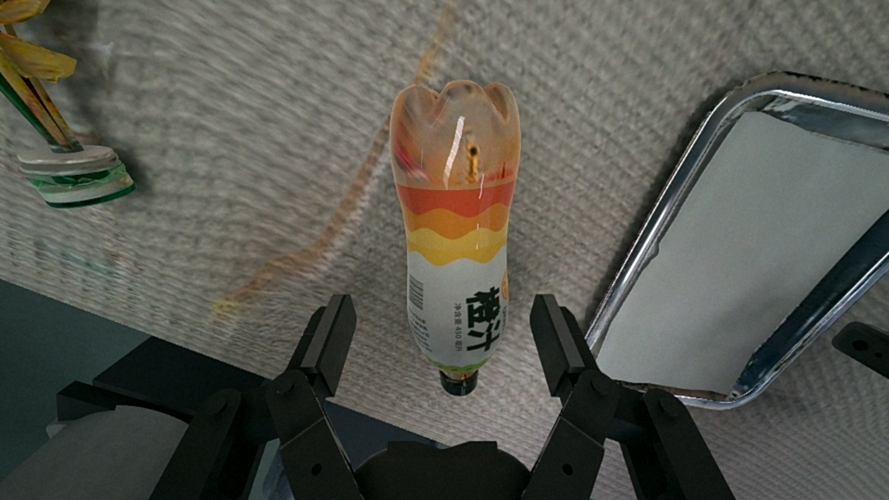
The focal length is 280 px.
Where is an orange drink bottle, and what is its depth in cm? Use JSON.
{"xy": [442, 204], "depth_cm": 13.1}
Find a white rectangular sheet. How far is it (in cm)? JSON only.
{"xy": [767, 194], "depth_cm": 19.1}
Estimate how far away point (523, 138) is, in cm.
18.0
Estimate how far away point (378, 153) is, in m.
0.185
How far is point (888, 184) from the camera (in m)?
0.187
